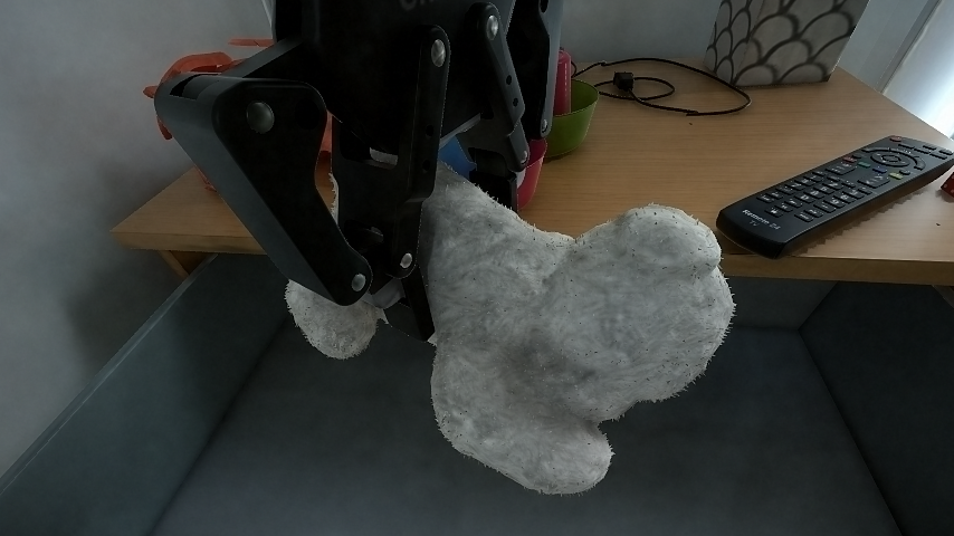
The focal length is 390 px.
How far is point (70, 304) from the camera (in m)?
0.449
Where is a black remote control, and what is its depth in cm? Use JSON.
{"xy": [832, 185], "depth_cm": 29.4}
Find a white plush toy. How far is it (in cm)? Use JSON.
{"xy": [524, 393], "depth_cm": 13.3}
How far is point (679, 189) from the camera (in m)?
0.356
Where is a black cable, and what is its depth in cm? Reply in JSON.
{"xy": [626, 84], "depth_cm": 51.7}
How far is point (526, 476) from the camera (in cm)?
12.4
